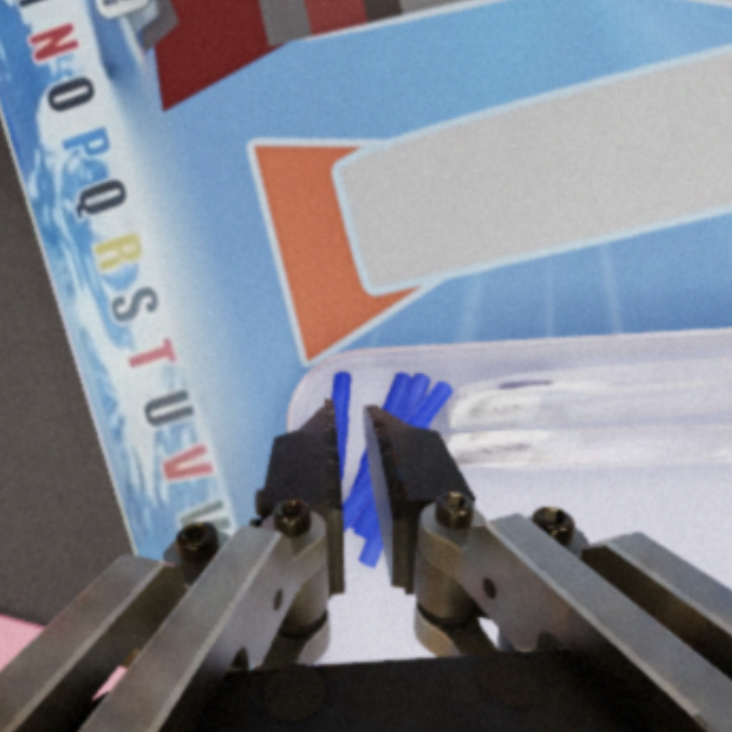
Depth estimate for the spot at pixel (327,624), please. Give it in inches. Around 2.7 inches.
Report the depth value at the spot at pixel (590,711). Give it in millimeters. About 40 millimeters.
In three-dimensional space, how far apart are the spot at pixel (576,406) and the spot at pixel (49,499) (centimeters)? Straight line: 39.2 centimeters.
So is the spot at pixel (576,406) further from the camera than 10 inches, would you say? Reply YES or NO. NO
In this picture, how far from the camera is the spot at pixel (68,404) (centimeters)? The spot at pixel (68,404) sits about 36.4 centimeters away.
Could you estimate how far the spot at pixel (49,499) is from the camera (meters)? The depth is 0.347 meters.
